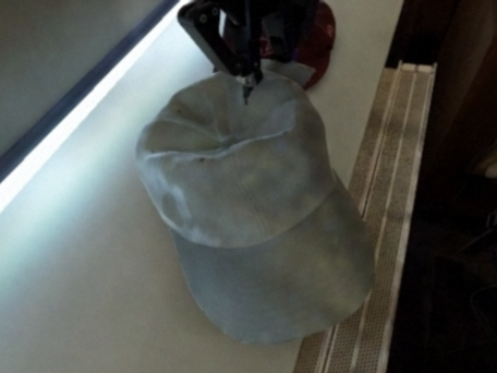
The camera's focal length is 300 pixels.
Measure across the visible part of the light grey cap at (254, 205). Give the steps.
True size: about 16.7 cm
Opposite edges: (171, 234), (338, 178)
Apparent size = sqrt((338 - 171)^2 + (234 - 178)^2) = 176 px
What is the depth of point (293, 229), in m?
0.242
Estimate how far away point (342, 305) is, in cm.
21.8
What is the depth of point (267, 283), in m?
0.230
